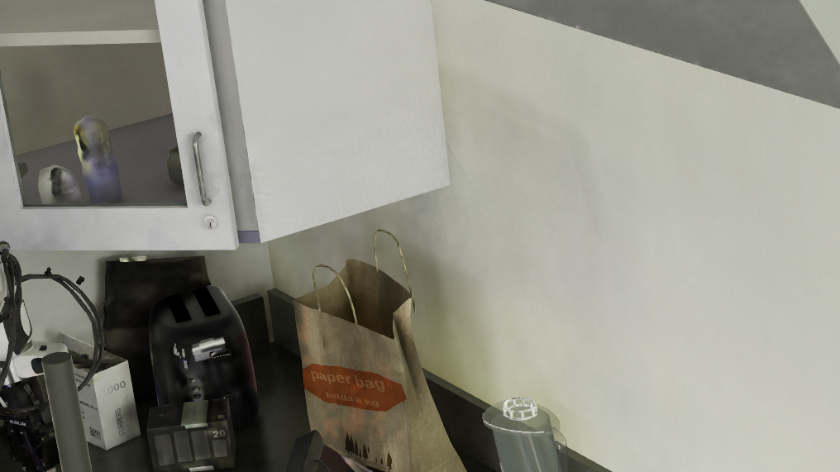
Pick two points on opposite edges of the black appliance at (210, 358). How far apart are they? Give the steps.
True size: about 17.4 cm
Edge pixels: (152, 368), (250, 352)
Size in the image = sqrt((250 - 152)^2 + (368 - 352)^2) = 99 px
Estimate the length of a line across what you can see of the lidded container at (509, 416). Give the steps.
True size: about 11.3 cm
Edge pixels: (482, 416), (557, 416)
Size in the image = 557 - 482 = 75 px
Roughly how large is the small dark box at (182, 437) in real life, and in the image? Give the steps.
True size: about 14.0 cm
Edge pixels: (148, 441), (233, 432)
Size in the image = sqrt((233 - 148)^2 + (441 - 432)^2) = 85 px
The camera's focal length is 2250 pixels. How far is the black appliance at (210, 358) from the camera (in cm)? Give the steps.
Distance from the camera = focal length * true size / size in the image = 2250 * 17.4 / 99 = 395.5 cm
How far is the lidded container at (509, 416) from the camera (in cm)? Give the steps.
Distance from the camera = focal length * true size / size in the image = 2250 * 11.3 / 75 = 339.0 cm
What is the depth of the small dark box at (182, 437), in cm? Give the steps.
Distance from the camera = focal length * true size / size in the image = 2250 * 14.0 / 85 = 370.6 cm
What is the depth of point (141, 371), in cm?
391.8
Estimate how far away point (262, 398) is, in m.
3.899
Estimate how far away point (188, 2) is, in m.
3.120
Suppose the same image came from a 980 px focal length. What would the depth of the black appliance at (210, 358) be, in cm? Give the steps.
Distance from the camera = focal length * true size / size in the image = 980 * 17.4 / 99 = 172.2 cm
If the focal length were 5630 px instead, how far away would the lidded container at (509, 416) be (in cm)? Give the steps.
Distance from the camera = focal length * true size / size in the image = 5630 * 11.3 / 75 = 848.3 cm
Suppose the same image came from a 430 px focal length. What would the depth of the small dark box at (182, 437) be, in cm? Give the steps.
Distance from the camera = focal length * true size / size in the image = 430 * 14.0 / 85 = 70.8 cm
